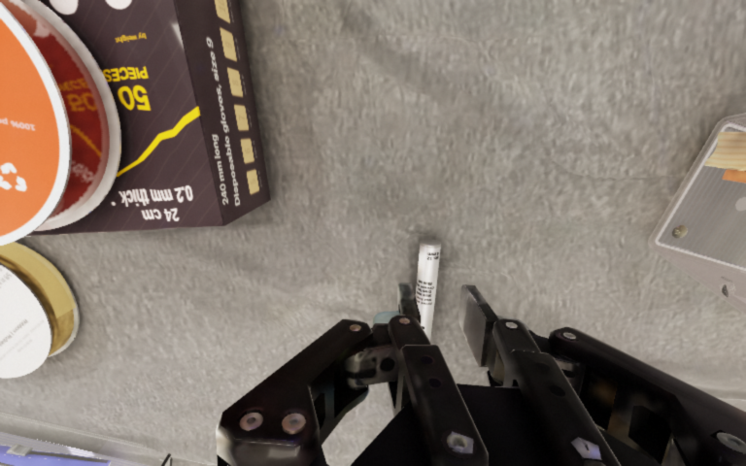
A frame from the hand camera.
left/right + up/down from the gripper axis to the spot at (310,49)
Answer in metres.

left: 0.068 / up: 0.131

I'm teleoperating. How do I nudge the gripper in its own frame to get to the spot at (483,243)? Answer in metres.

right: 0.037 / up: 0.019 / forward: 0.047

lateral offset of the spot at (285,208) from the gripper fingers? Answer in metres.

left: 0.090

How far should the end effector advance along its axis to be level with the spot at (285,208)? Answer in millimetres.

46

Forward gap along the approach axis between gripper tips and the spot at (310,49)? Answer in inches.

1.6

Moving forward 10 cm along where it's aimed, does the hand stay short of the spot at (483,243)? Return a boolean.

false

